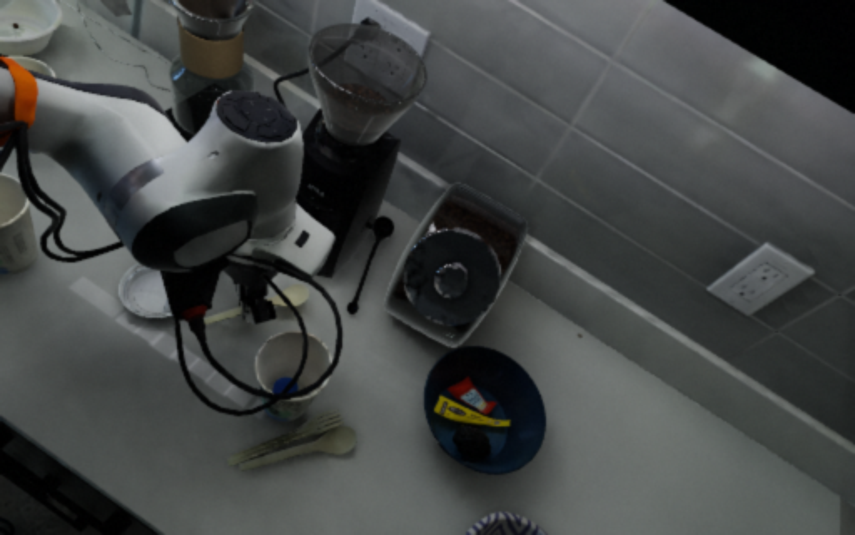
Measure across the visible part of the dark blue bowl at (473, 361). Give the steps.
Actual size: about 16.9 cm
Edge pixels: (485, 347), (485, 473)
Apparent size = 473 - 347 = 126 px
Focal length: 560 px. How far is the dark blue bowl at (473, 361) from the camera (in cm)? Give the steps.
Distance = focal length * actual size / apparent size = 560 * 16.9 / 126 = 75.1 cm
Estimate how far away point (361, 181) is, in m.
0.71
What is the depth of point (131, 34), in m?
1.01
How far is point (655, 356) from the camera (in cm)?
90.8
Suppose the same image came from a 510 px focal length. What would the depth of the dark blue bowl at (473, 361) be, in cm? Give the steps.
Distance = focal length * actual size / apparent size = 510 * 16.9 / 126 = 68.4 cm
